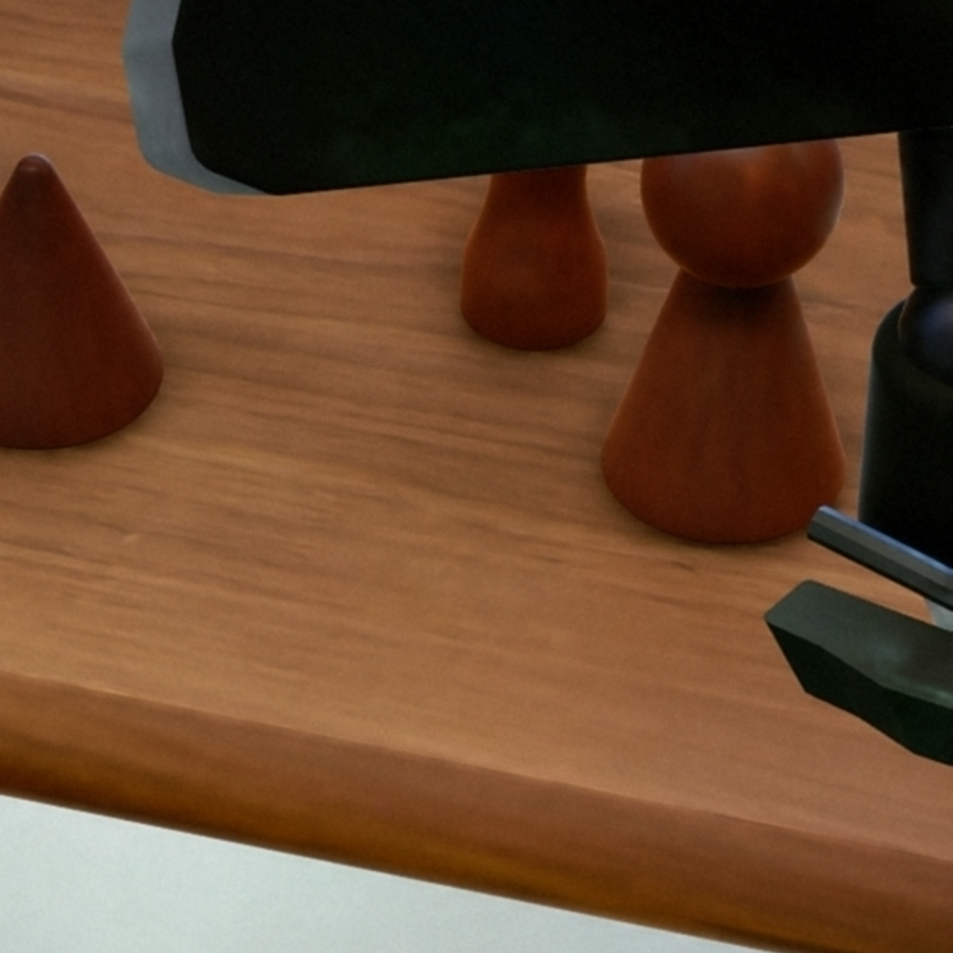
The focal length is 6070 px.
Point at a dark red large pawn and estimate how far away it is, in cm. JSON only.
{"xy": [695, 393], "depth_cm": 94.2}
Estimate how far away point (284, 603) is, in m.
0.943
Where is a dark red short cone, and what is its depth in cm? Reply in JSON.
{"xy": [44, 364], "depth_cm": 96.5}
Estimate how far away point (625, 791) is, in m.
0.911
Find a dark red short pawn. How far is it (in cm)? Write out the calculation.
Position in the image: (504, 279)
Edge pixels: (461, 268), (606, 253)
Size in pixels = √((606 - 461)² + (268 - 253)²) = 146 px
Real size ≈ 2.4 cm
Distance from the camera = focal length × real size / size in pixels = 6070 × 2.4 / 146 = 99.8 cm
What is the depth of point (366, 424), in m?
0.976
